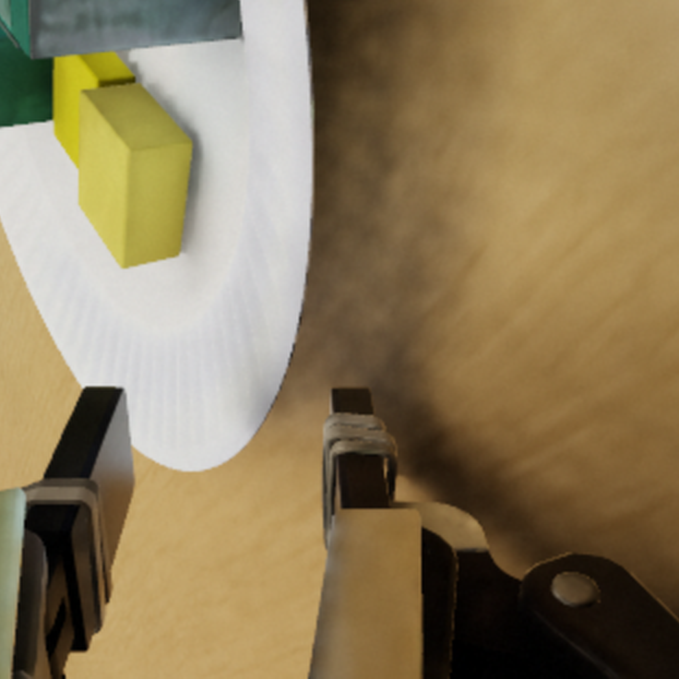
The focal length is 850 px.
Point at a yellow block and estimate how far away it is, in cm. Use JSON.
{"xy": [143, 195], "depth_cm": 18.6}
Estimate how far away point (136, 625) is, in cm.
32.9
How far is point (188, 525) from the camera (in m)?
0.25
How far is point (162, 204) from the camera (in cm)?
19.1
